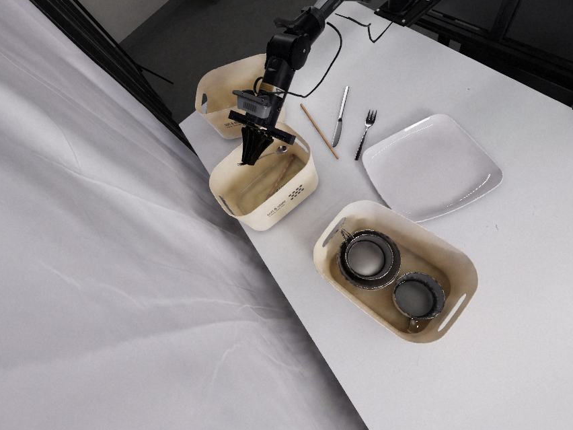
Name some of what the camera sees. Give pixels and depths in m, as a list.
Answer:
- gray metal cup [425,301]: 0.581 m
- white square plate [452,177]: 0.650 m

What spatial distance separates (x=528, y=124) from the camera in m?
0.650

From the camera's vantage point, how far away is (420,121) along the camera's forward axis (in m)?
0.702

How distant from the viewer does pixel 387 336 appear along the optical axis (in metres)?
0.584

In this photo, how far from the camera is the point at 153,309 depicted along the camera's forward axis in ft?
1.050

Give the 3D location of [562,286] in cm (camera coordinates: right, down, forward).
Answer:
(49.3, 12.7, 53.8)

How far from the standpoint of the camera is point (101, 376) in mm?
213

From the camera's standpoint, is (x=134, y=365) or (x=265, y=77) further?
(x=265, y=77)

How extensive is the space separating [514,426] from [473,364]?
0.095 m

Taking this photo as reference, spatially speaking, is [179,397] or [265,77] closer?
[179,397]

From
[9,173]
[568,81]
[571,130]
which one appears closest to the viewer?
[9,173]

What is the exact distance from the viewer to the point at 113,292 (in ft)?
0.921

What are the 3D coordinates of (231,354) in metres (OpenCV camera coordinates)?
(-0.084, 0.208, 0.410)

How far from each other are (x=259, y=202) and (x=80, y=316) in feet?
1.866

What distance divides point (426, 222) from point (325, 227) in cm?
22.4

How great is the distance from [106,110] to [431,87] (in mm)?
836

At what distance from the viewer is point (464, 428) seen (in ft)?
1.659

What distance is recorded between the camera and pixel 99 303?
25.6 cm
